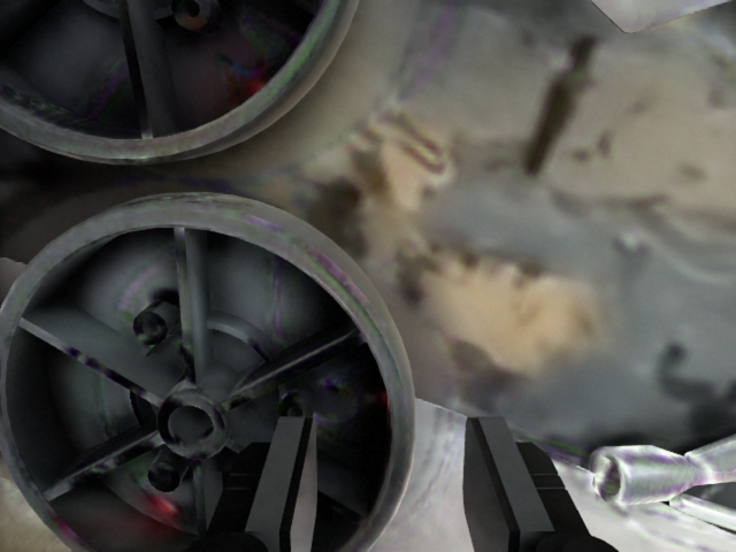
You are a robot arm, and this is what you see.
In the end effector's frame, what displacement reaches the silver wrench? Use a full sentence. Measured from the fingertips in the gripper frame, the silver wrench lies 7 cm right, 4 cm down and 6 cm forward.
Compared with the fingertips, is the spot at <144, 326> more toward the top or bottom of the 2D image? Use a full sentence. The spot at <144, 326> is nearer the top of the 2D image than the fingertips.
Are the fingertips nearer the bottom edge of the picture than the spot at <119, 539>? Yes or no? No.
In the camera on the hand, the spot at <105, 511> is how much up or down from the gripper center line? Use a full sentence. The gripper-frame vertical offset from the gripper line to the spot at <105, 511> comes out to 4 cm down.
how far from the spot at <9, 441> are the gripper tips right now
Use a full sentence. The gap from the gripper tips to the spot at <9, 441> is around 10 cm.
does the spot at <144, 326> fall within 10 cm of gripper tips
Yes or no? yes
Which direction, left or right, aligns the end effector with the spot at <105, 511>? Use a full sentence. With the gripper as reference, the spot at <105, 511> sits to the left.
